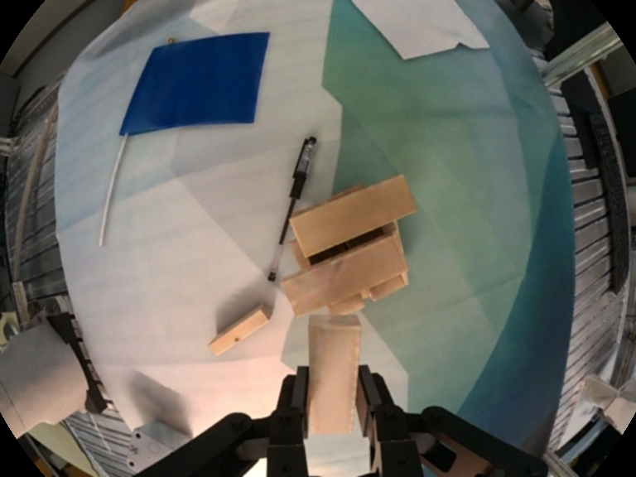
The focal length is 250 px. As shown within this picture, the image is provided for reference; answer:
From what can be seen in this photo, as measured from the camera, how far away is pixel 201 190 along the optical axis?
246mm

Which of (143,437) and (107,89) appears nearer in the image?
(143,437)

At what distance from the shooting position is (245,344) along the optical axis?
0.253 meters

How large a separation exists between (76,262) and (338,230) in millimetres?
388

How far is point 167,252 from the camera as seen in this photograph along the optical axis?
0.248 meters

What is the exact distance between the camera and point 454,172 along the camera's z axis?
248mm

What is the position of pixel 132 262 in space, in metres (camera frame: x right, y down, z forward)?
(-0.230, 0.029, 0.248)

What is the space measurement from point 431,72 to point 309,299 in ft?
0.993

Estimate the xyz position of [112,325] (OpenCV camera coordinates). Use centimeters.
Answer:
(-28.8, 12.1, 25.1)

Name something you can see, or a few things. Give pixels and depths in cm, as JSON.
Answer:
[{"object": "wooden block", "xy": [334, 344], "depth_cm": 11.1}, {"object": "small blue flag", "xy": [185, 69], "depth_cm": 23.5}]

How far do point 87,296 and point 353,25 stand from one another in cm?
53.0

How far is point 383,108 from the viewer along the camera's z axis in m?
0.245

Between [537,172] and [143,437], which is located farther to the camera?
[537,172]

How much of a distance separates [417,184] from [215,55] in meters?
0.292

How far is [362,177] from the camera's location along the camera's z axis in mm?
247

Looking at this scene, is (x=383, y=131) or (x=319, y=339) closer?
(x=319, y=339)

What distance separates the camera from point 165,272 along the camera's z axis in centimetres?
24.9

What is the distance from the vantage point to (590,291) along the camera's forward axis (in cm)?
25.8
